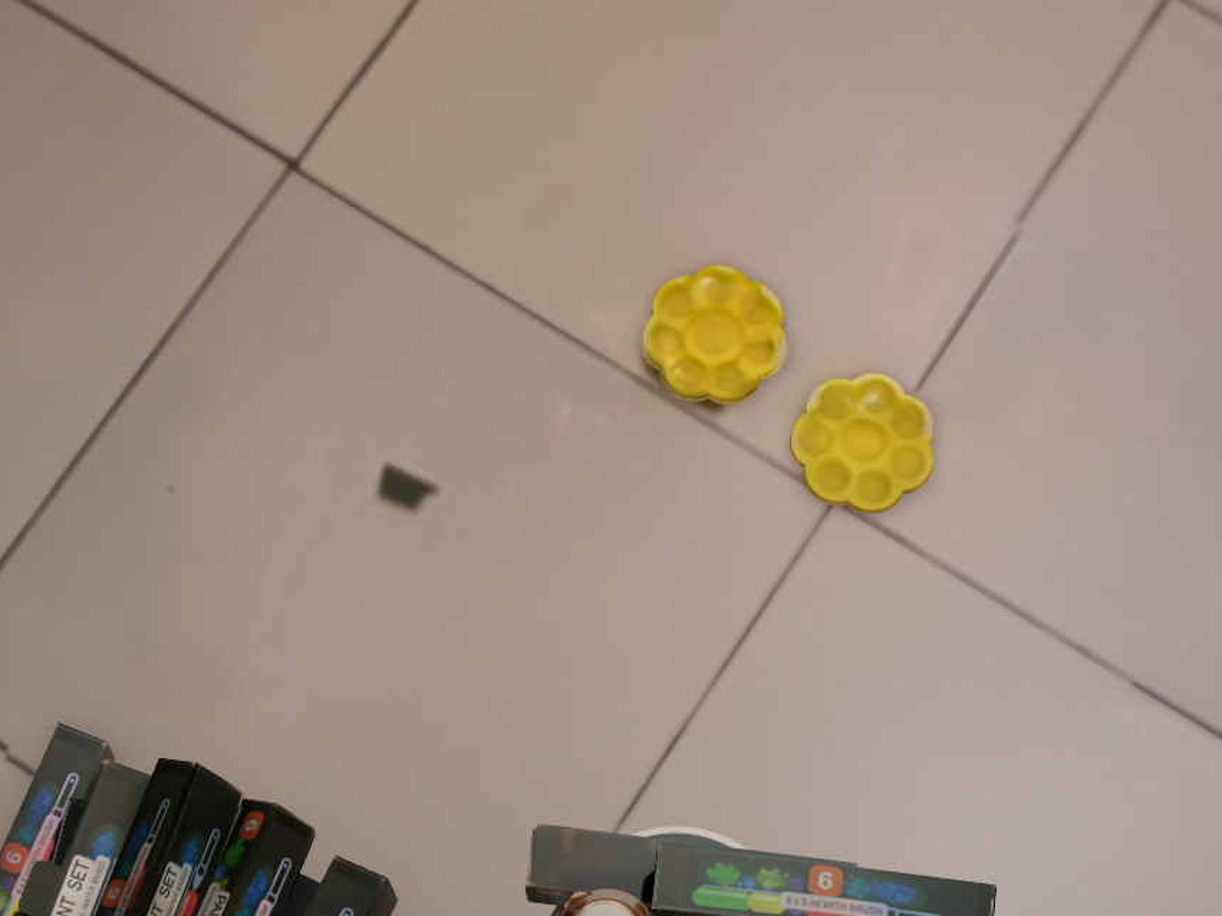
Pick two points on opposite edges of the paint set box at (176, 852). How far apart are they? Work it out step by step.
True size: about 5.4 cm
Edges: (128, 833), (215, 868)
Size in the image = sqrt((215 - 128)^2 + (868 - 833)^2) = 94 px
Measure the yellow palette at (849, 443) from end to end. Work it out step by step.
True size: about 8.9 cm
Edges: (789, 443), (931, 443)
Size in the image = 931 - 789 = 142 px
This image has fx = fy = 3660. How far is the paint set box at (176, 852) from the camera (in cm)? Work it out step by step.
Depth = focal length * true size / size in the image = 3660 * 5.4 / 94 = 210.3 cm
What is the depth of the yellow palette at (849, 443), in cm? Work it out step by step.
Depth = focal length * true size / size in the image = 3660 * 8.9 / 142 = 229.4 cm
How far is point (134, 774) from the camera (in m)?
2.143
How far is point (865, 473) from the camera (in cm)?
229.9
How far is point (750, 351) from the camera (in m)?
2.329
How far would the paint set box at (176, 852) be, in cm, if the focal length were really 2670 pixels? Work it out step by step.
Depth = focal length * true size / size in the image = 2670 * 5.4 / 94 = 153.4 cm
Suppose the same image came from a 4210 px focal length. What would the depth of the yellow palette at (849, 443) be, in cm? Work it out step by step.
Depth = focal length * true size / size in the image = 4210 * 8.9 / 142 = 263.9 cm
